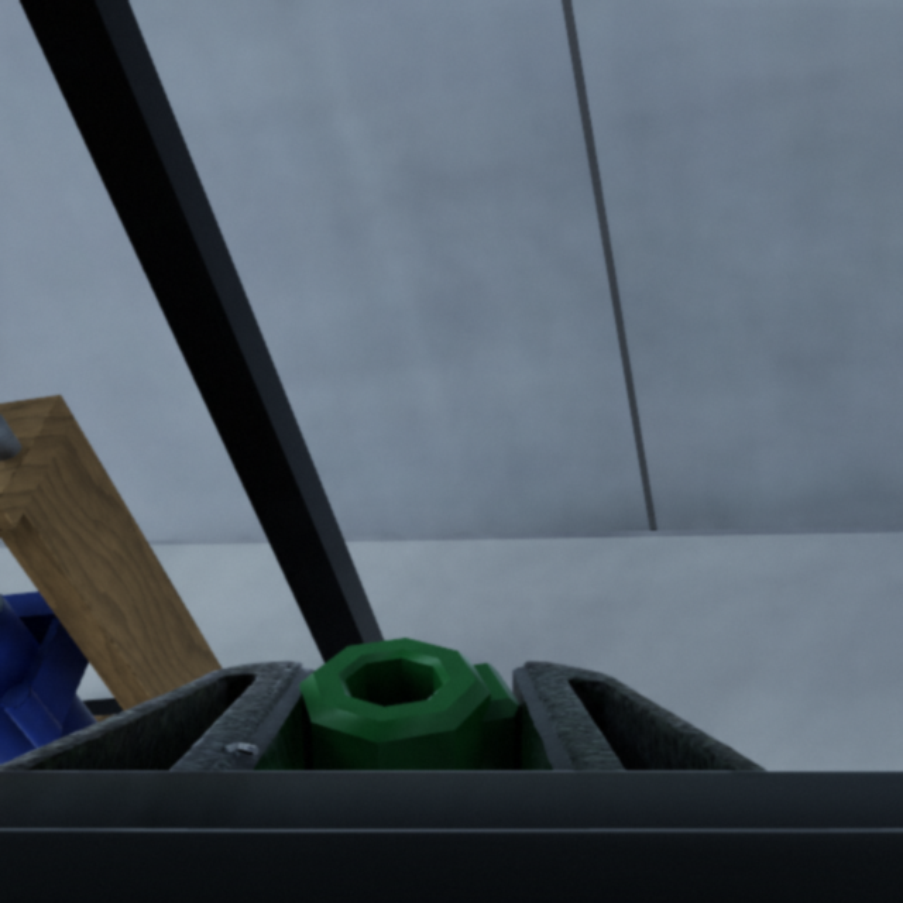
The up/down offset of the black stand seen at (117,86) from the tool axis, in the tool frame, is 4 in up.
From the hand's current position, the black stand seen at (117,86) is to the left.
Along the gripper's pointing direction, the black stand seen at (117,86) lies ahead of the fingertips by 5 in.
